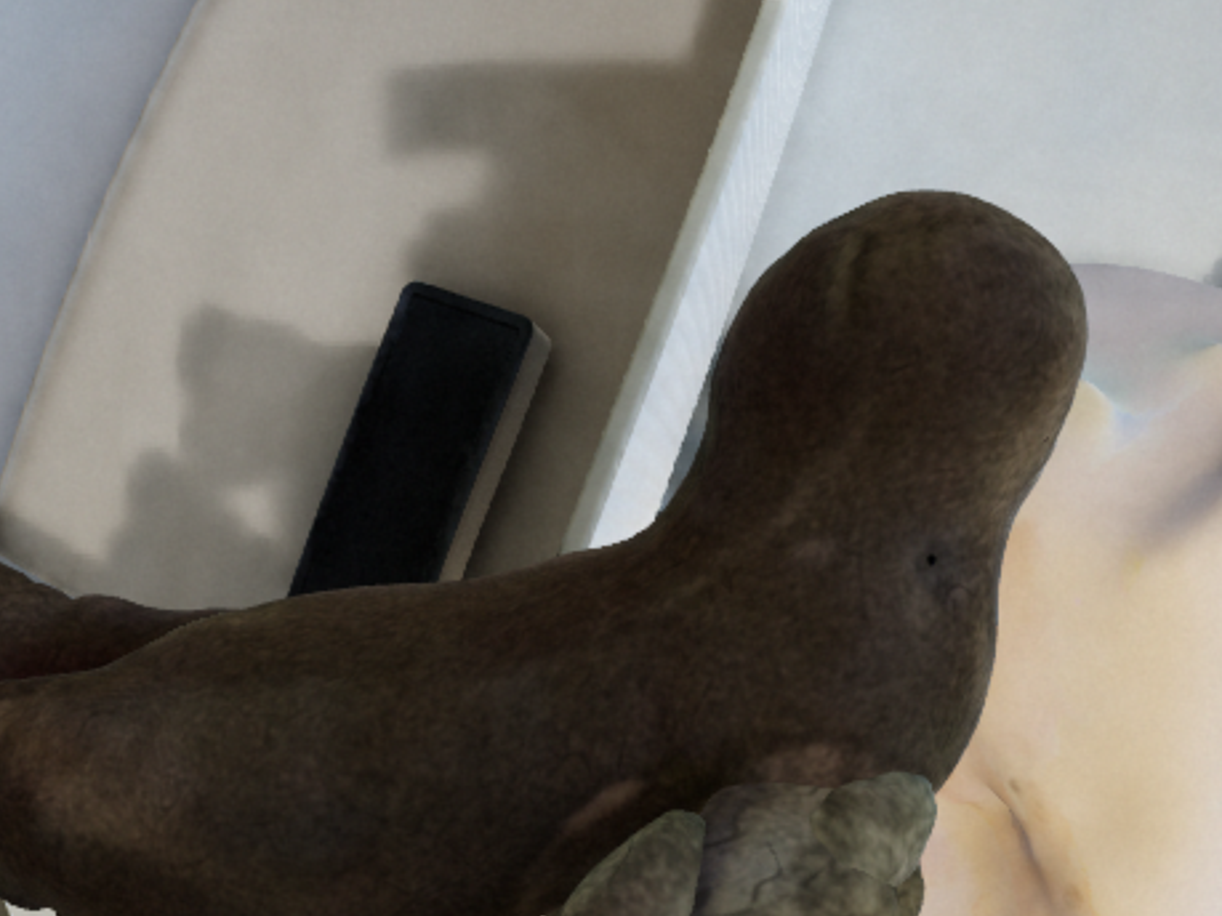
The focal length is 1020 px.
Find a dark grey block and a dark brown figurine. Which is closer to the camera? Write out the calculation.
Dark grey block: pixel (432, 459), depth ≈ 33.6 cm
Dark brown figurine: pixel (882, 461), depth ≈ 10.1 cm
Depths: 10.1 < 33.6
Answer: dark brown figurine
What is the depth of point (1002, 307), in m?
0.09
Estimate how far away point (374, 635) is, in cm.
10.7
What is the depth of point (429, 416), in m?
0.34
